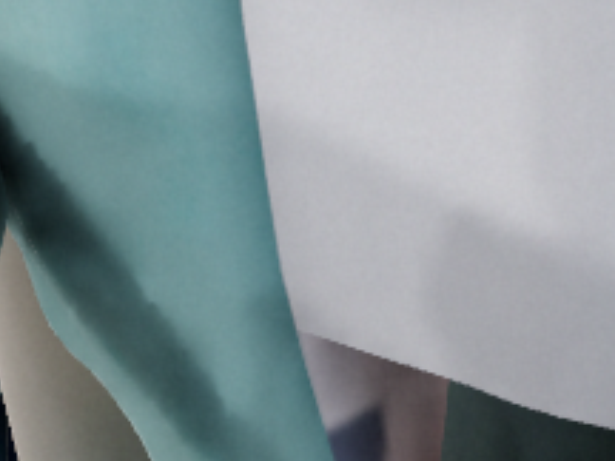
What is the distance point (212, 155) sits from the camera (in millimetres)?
78

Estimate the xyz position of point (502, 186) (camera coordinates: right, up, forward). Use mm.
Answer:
(11, 2, 66)

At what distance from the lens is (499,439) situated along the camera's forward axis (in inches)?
10.67

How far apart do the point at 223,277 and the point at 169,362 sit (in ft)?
0.037

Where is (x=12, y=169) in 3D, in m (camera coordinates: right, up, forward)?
(-0.023, 0.005, 0.091)

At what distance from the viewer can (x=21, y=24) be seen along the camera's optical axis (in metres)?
0.079

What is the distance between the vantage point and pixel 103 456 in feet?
1.039

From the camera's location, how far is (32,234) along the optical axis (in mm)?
93

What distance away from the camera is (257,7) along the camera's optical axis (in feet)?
0.236

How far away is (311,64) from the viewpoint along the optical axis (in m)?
0.071

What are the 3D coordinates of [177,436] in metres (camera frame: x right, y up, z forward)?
(-0.010, -0.016, 0.094)

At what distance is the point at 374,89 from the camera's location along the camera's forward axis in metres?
0.069

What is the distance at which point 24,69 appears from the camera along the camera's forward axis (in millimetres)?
82
